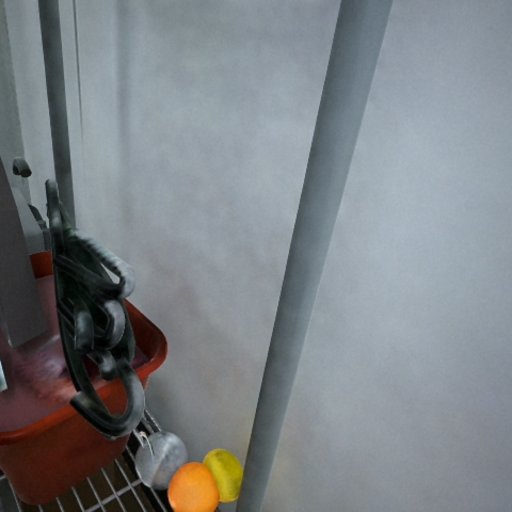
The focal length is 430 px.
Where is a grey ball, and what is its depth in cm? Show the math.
Pixel: (154, 463)
Edges: (135, 460), (187, 456)
Size in pixels = sqrt((187 - 135)^2 + (460 - 456)^2) = 52 px
Physical size: about 6.3 cm
Distance from the camera = focal length * physical size / size in pixels = 430 * 6.3 / 52 = 52.1 cm
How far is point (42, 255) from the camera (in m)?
0.621
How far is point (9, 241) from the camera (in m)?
0.443
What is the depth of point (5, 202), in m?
0.454
